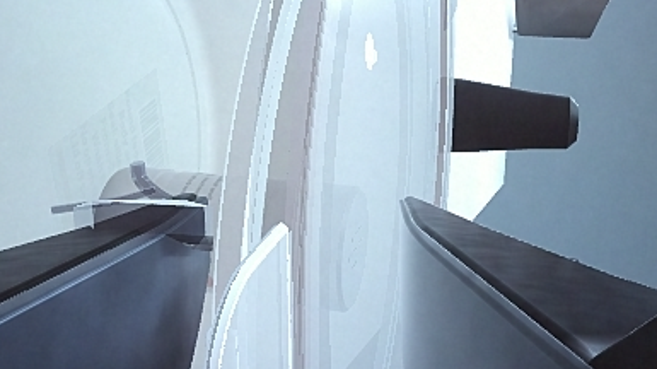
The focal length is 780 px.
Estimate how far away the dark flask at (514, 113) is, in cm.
88.2
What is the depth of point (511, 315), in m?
0.051
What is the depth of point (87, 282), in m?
0.061
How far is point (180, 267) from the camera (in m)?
0.082
